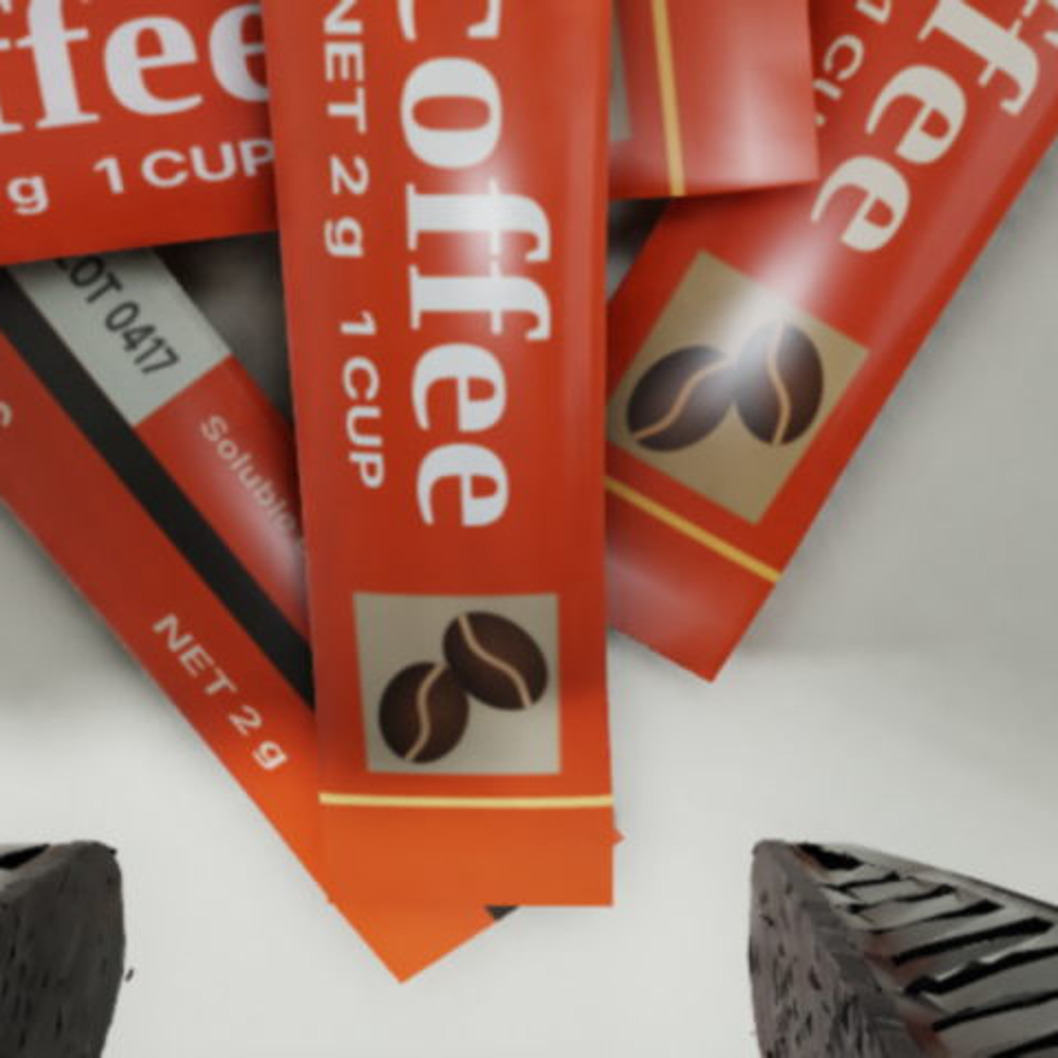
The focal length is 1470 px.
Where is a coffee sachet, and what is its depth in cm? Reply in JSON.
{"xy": [488, 329], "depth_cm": 10.7}
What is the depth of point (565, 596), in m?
0.116
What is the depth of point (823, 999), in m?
0.069
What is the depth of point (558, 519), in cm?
11.3
